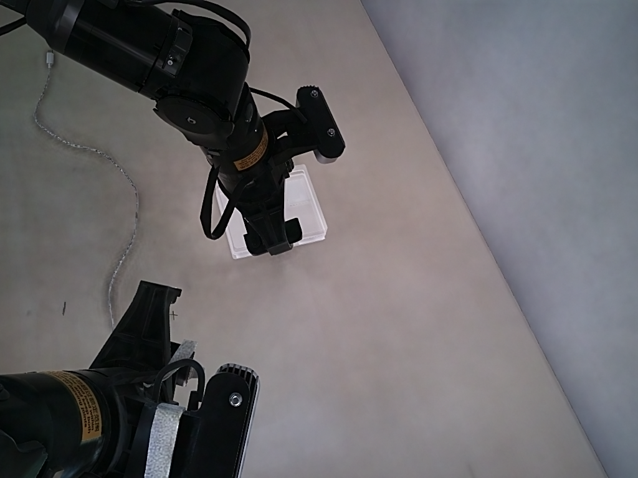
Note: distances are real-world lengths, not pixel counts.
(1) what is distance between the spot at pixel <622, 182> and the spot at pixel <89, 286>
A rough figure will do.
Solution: 20 in
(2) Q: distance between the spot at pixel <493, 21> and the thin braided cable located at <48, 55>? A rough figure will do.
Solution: 21 in
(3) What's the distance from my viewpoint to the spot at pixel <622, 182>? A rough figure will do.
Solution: 17 in
